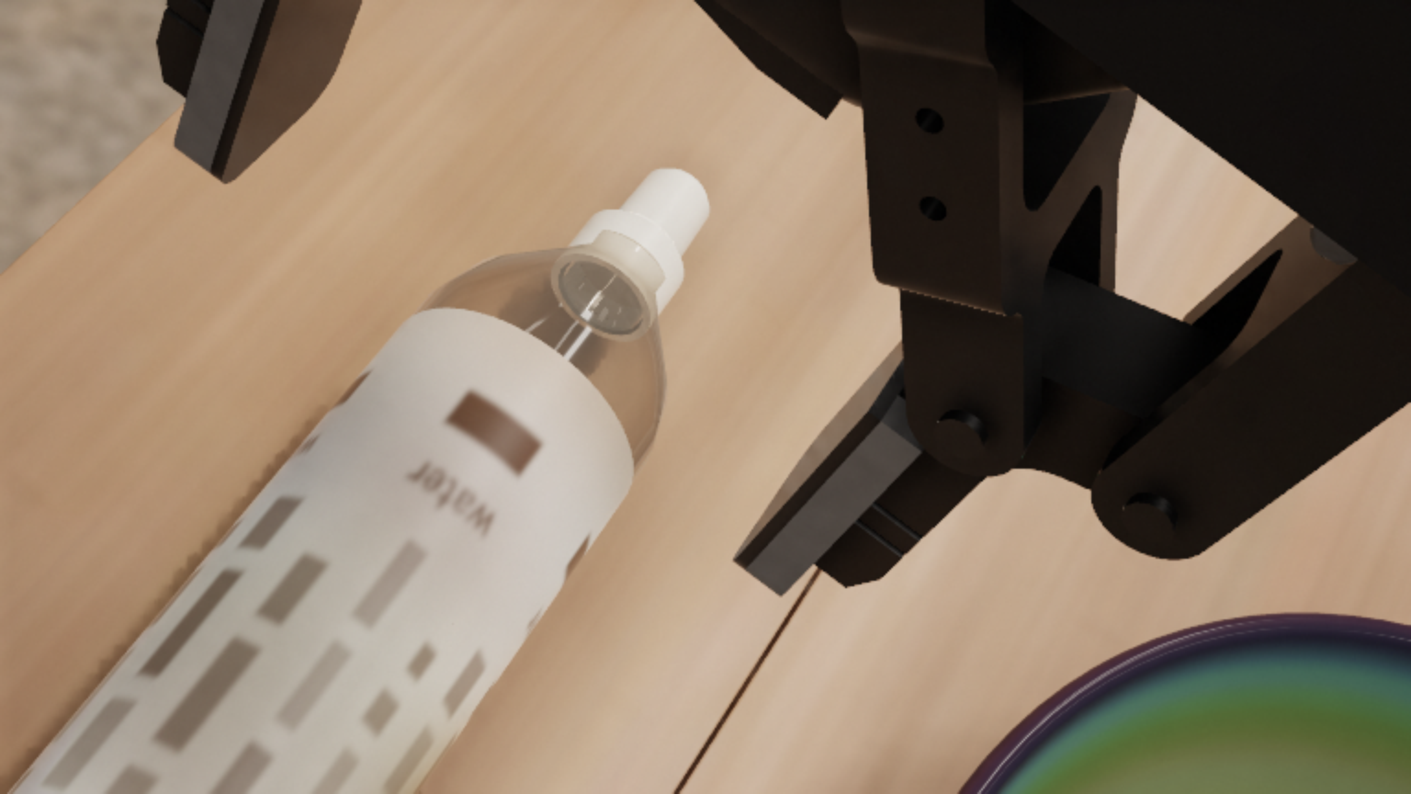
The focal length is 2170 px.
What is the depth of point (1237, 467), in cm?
19.1
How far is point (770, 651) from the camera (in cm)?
40.3
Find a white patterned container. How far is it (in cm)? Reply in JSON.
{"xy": [397, 544], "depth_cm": 33.1}
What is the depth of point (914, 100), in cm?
17.4
